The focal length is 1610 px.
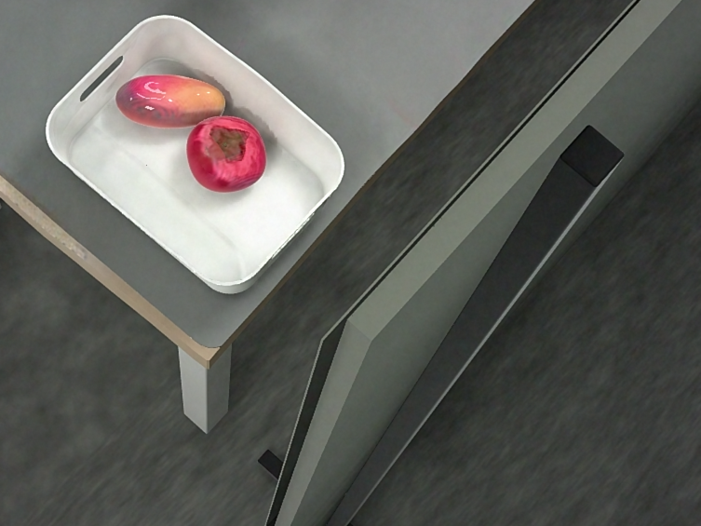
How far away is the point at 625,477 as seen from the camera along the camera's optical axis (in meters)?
2.55

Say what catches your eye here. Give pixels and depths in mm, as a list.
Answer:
- red persimmon (222,168): 1736 mm

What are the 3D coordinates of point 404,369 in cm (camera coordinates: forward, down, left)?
(107.8, 7.1, -3.6)

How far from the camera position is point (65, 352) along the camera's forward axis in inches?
99.37

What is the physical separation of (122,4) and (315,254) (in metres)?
0.83

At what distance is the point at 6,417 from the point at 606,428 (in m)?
0.94

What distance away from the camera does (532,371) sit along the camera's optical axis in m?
2.58

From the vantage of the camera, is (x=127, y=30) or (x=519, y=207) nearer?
(x=519, y=207)

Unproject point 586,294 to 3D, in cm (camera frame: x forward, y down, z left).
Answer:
(262.1, 5.2, -38.3)

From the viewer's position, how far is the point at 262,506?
8.155 ft

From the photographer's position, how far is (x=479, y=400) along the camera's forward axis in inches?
100.75

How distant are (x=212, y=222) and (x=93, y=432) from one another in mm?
814

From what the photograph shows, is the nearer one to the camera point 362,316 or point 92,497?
point 362,316

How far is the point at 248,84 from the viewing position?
5.778ft

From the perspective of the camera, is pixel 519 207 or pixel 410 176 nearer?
pixel 519 207

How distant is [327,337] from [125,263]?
110.3 centimetres

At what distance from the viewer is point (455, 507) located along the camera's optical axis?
2511 mm

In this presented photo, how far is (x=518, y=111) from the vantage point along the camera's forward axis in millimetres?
2697
